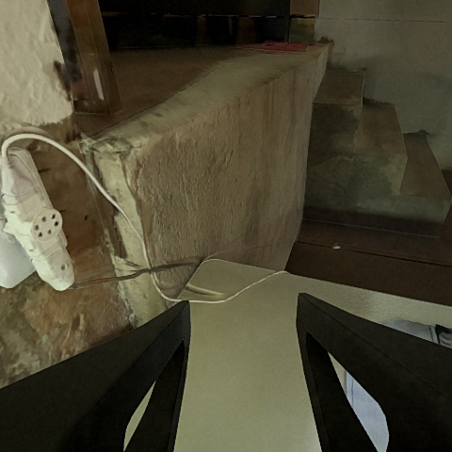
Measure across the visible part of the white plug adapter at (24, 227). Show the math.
Actual size ~ 5.0 cm
Edge pixels: (7, 239), (53, 208)
Apparent size = sqrt((53 - 7)**2 + (239 - 208)**2) = 55 px
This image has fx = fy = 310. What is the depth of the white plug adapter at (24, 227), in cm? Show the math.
Distance = focal length * actual size / apparent size = 310 * 5.0 / 55 = 28.2 cm
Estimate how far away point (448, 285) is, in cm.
157.5
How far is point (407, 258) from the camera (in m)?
1.764
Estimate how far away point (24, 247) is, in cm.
29.1
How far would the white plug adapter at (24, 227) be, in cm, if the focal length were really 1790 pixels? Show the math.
Distance = focal length * actual size / apparent size = 1790 * 5.0 / 55 = 162.7 cm
